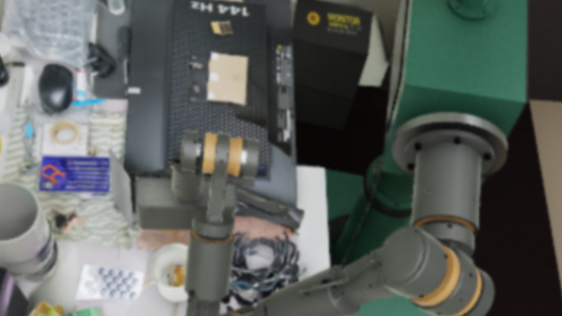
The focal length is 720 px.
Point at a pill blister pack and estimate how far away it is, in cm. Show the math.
Location: (117, 287)
Edge pixels: (80, 282), (142, 282)
Apparent span = 142 - 80 = 62 px
Physical span ≈ 10.5 cm
Depth = focal length · physical span / apparent span = 720 · 10.5 / 62 = 121.9 cm
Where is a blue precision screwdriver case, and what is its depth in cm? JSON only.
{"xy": [60, 162], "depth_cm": 134.2}
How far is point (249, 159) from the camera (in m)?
0.926
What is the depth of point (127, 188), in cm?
123.1
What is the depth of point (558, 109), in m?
2.601
